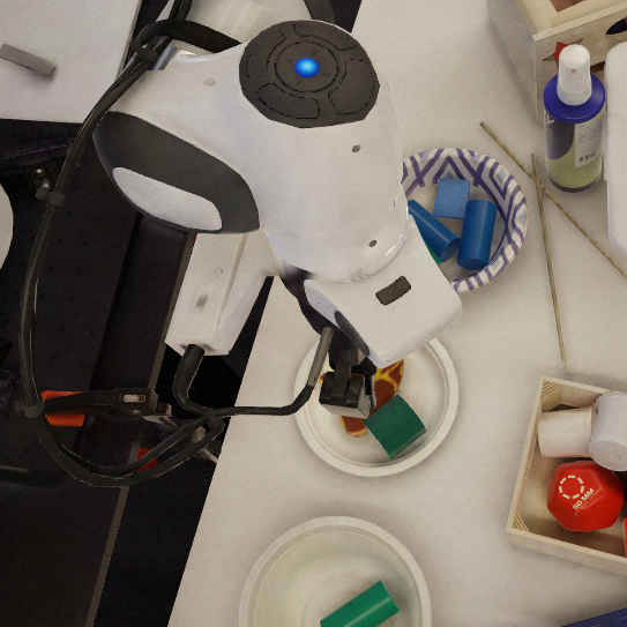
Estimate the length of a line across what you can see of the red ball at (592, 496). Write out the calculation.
Physical size ≈ 6.0 cm
Endpoints: (547, 496), (623, 496)
Size in the image = 623 − 547 = 76 px
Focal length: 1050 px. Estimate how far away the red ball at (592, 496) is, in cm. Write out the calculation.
Depth = focal length × physical size / size in the image = 1050 × 6.0 / 76 = 82.9 cm
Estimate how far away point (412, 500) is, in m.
0.905
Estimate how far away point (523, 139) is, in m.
1.025
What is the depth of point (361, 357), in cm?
72.8
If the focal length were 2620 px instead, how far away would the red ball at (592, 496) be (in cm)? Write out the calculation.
Depth = focal length × physical size / size in the image = 2620 × 6.0 / 76 = 206.8 cm
